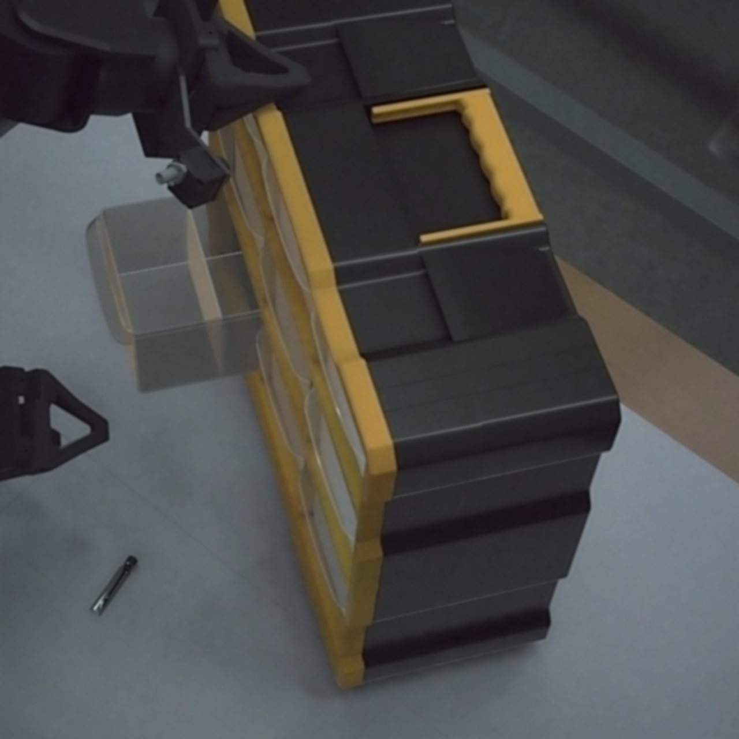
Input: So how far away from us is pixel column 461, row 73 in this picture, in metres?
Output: 1.17 m
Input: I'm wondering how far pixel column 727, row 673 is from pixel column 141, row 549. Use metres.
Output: 0.42 m
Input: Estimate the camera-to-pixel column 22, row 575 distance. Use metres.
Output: 1.29 m
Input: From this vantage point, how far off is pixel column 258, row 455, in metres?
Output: 1.36 m
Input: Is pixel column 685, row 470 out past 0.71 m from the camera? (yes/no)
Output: yes
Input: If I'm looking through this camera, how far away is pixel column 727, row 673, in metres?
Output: 1.29 m
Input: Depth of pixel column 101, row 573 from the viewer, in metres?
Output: 1.29 m
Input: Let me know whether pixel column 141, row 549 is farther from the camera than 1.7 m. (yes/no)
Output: no
